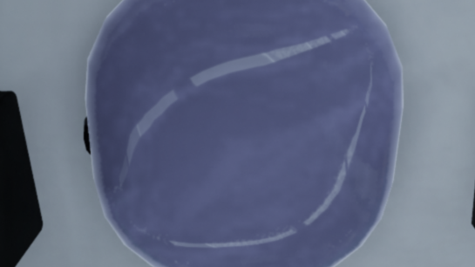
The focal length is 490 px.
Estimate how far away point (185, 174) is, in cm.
7.1
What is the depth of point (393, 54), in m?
0.073
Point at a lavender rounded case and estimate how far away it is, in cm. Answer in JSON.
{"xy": [192, 131], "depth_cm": 6.8}
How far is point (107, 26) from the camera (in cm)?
7.0
